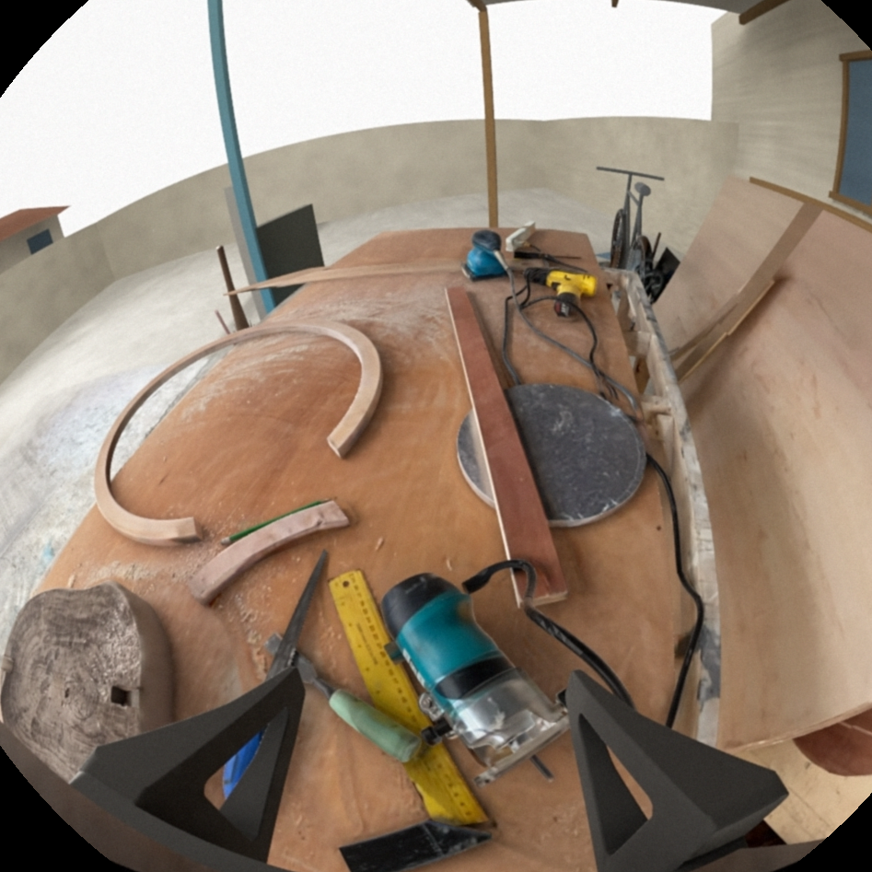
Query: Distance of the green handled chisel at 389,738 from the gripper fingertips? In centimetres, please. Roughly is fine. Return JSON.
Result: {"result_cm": 21}
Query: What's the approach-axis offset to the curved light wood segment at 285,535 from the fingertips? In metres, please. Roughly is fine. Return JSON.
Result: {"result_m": 0.29}
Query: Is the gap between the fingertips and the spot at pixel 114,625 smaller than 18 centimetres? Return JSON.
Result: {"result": false}
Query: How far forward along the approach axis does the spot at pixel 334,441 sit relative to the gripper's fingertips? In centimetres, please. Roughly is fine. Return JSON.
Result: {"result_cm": 41}
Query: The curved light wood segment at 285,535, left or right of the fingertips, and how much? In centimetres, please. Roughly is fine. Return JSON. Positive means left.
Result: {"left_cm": 19}
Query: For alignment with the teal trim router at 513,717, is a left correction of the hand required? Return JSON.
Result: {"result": false}
